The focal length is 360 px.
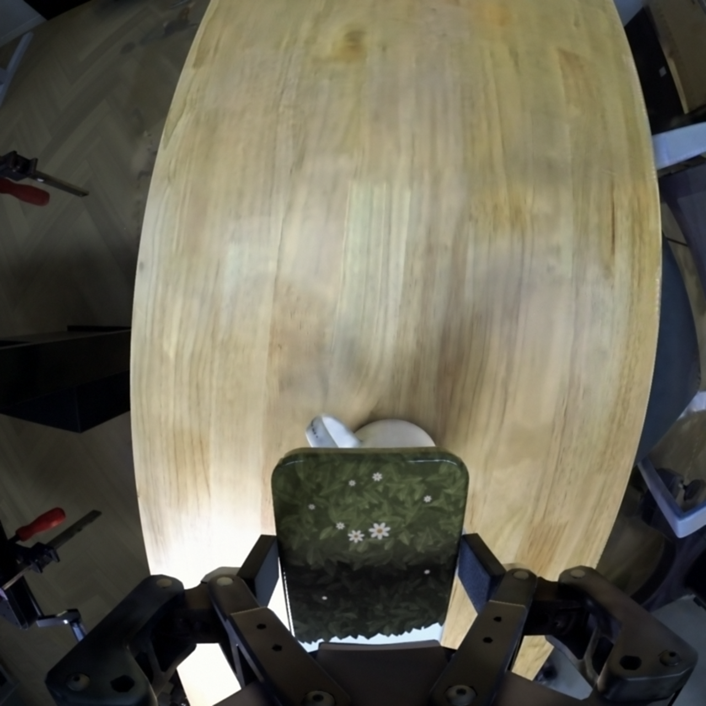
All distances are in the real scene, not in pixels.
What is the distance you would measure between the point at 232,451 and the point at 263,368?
0.08 m

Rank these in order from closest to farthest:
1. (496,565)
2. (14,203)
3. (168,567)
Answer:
(496,565) < (168,567) < (14,203)

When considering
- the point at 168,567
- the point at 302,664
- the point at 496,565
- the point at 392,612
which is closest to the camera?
the point at 302,664

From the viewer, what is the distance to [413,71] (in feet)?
0.86

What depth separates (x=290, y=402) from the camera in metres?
0.30

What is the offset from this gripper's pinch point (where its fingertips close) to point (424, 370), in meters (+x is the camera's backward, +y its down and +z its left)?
(-0.147, -0.071, -0.051)

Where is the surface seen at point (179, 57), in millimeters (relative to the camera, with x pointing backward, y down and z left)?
(-888, -1051, 616)

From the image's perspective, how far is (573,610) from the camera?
0.08 m

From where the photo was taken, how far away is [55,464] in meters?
1.05

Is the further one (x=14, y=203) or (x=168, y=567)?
(x=14, y=203)

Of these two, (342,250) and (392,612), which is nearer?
(392,612)

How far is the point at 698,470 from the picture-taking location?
0.98 m

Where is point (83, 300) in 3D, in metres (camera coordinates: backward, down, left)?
(-0.980, -0.176, 0.903)

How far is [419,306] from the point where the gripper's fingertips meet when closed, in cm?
19.3

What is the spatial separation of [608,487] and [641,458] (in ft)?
1.22

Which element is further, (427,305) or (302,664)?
(427,305)

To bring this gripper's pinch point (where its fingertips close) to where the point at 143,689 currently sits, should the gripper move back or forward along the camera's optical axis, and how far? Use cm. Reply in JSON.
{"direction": "back", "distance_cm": 10.2}

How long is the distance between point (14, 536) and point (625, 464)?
2.558 ft

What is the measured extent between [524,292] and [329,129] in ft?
0.71

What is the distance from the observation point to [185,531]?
31.3cm

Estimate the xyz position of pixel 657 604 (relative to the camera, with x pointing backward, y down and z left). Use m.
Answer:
(-0.779, 0.934, -1.131)

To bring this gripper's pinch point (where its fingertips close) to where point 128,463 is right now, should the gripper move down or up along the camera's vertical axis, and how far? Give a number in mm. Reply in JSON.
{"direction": "down", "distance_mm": 288}

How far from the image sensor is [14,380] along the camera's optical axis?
34.5cm

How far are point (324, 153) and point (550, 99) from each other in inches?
9.20

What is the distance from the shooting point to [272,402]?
296 millimetres

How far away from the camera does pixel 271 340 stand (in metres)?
0.29

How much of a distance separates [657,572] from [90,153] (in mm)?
2563
